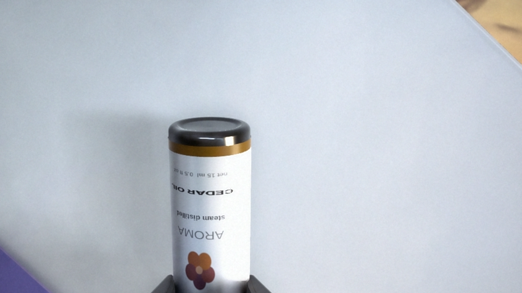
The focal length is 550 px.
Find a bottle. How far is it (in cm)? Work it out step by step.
Pixel: (197, 254)
Edge pixels: (171, 225), (249, 225)
Size in pixels = 249 - 171 = 78 px
Actual size ≈ 2.3 cm
Depth = focal length × actual size / size in pixels = 550 × 2.3 / 78 = 16.2 cm
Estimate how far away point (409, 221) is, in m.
0.207
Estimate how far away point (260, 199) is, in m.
0.205
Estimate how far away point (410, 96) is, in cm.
19.4
